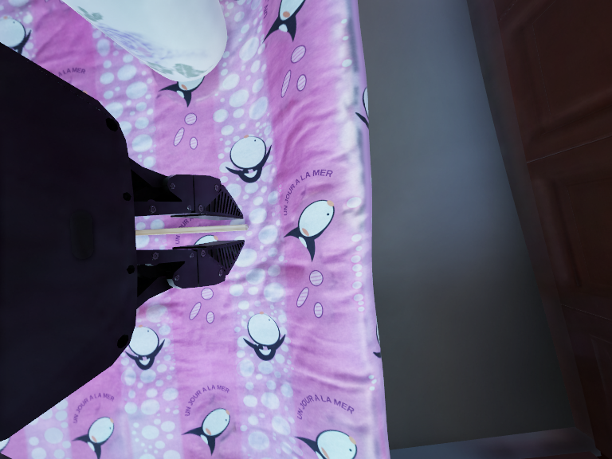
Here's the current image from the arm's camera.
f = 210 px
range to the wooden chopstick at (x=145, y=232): 23.9 cm
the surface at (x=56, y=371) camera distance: 5.0 cm
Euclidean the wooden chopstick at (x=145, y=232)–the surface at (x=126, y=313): 21.3 cm
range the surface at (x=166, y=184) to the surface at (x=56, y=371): 8.3 cm
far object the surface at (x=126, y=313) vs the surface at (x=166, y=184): the surface at (x=166, y=184)
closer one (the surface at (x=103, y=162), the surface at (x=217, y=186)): the surface at (x=103, y=162)
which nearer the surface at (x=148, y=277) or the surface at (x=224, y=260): the surface at (x=148, y=277)
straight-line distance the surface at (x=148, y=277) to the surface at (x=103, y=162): 6.0 cm
